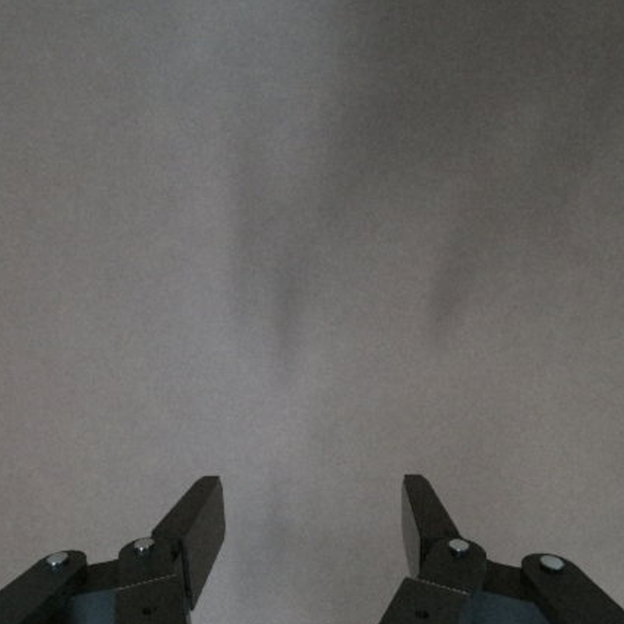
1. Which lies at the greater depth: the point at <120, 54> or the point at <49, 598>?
The point at <120, 54>
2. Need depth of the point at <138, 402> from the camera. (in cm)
22.7 cm
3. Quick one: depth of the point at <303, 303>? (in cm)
21.5 cm
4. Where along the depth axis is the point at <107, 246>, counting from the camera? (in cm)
21.4 cm
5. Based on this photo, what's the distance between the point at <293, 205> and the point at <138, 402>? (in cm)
11.7 cm
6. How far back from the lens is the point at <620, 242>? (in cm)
20.5 cm
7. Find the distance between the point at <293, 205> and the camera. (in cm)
20.7 cm
